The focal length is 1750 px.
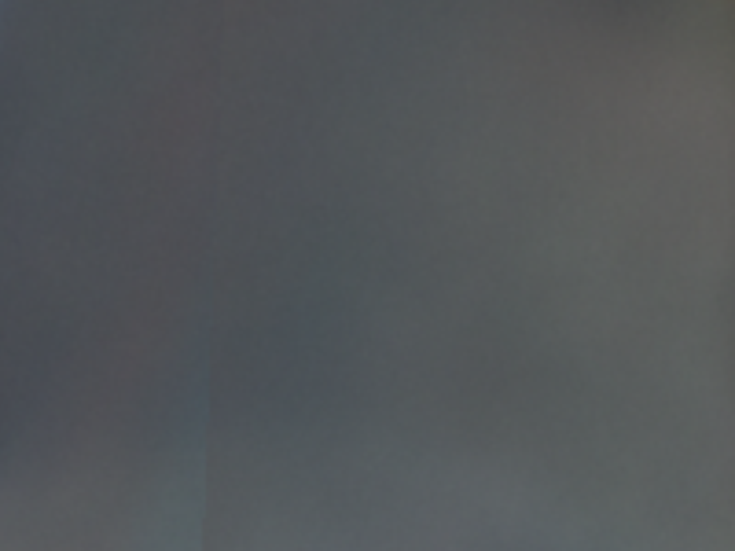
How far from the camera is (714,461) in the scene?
103 mm

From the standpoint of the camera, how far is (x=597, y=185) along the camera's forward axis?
3.97 inches

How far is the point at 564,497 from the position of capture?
0.372 ft

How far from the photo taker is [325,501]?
12.1 cm

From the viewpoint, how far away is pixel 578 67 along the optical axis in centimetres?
9.8

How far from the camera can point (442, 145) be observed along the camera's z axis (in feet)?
0.338
